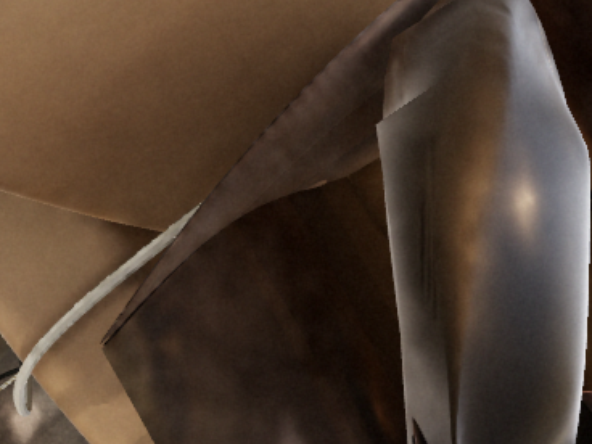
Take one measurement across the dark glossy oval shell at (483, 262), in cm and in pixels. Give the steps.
Actual span ≈ 5.0 cm
Edge pixels: (392, 272), (588, 252)
Span in pixels = √((588 − 392)² + (272 − 252)²) = 197 px
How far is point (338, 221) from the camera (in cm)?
42.4
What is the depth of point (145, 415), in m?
0.177
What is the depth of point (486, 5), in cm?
13.8
